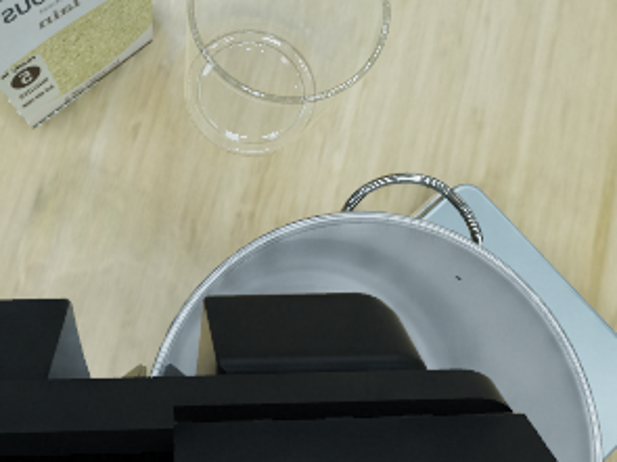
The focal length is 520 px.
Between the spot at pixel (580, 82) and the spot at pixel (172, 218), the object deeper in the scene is the spot at pixel (580, 82).
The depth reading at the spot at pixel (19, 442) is 1.4 inches.
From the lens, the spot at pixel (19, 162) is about 10.7 inches away.
